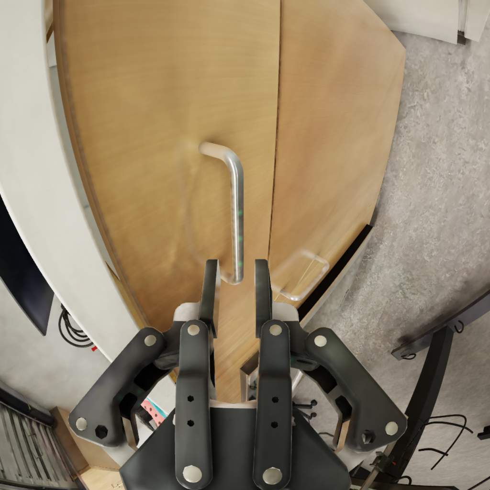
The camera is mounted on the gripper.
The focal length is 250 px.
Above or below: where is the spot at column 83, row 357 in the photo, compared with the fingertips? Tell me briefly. The spot at column 83, row 357 appears below the fingertips in the photo.
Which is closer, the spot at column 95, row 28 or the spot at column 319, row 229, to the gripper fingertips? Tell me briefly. Go with the spot at column 95, row 28.
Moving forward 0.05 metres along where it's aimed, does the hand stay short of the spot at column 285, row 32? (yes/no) Yes.
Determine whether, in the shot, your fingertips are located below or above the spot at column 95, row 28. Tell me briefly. The fingertips appear below the spot at column 95, row 28 in the shot.
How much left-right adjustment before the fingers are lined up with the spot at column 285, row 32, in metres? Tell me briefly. Roughly 0.035 metres right.
